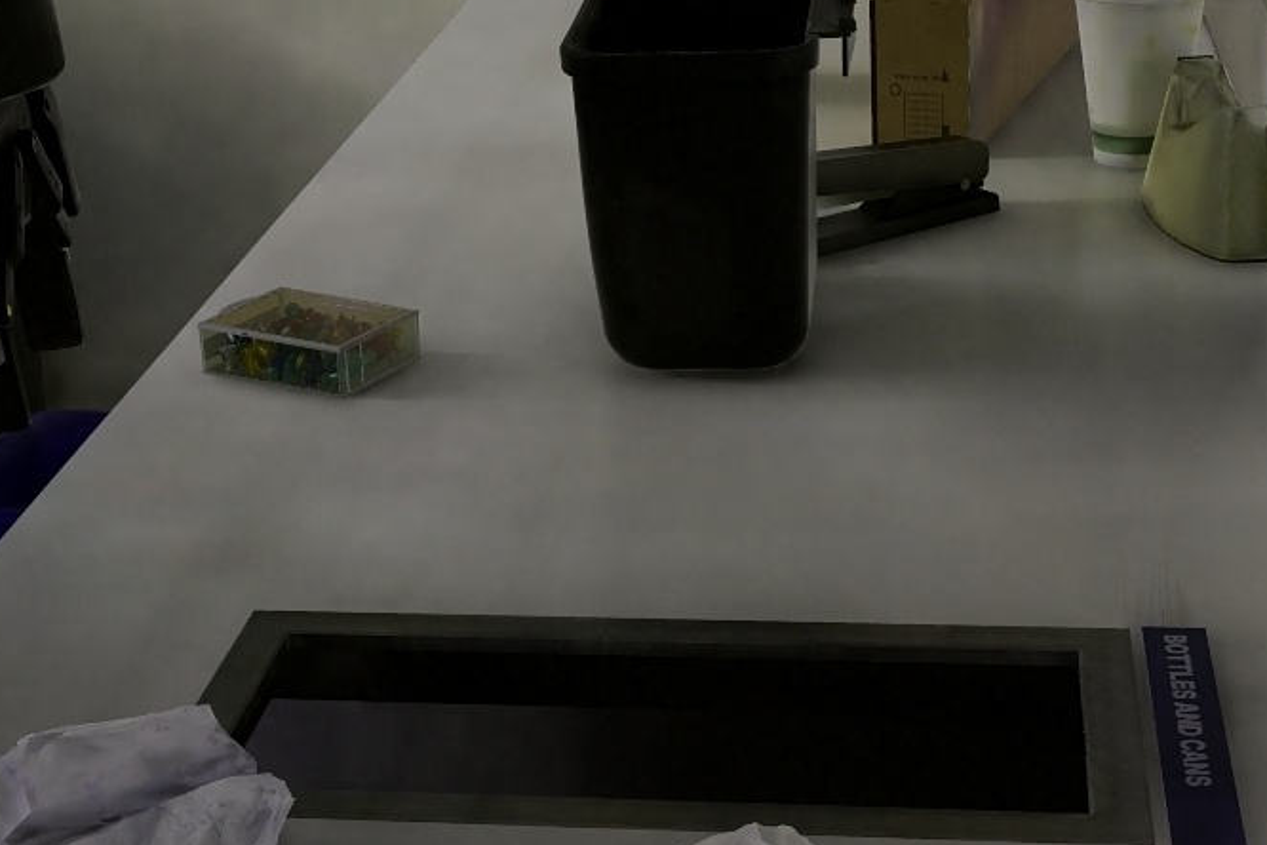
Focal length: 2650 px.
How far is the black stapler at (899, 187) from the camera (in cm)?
153.4
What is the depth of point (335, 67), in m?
2.953
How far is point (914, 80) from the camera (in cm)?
168.2
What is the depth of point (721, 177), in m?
1.278
